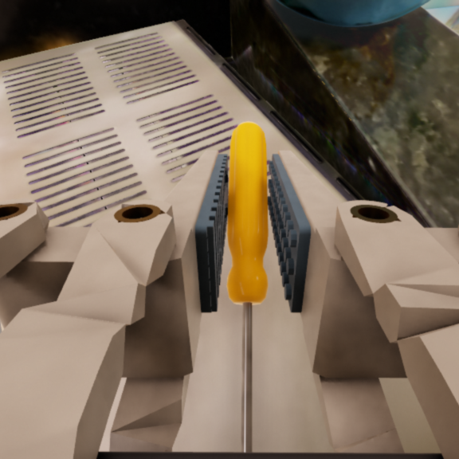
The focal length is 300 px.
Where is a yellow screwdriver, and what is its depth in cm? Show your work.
Pixel: (252, 280)
Edges: (227, 286), (268, 286)
Size in the image = 268 - 227 = 41 px
Real size: about 1.2 cm
Distance = focal length * real size / size in the image = 300 * 1.2 / 41 = 8.8 cm
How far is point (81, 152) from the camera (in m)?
0.187
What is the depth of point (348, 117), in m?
0.308
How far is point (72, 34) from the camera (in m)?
0.608
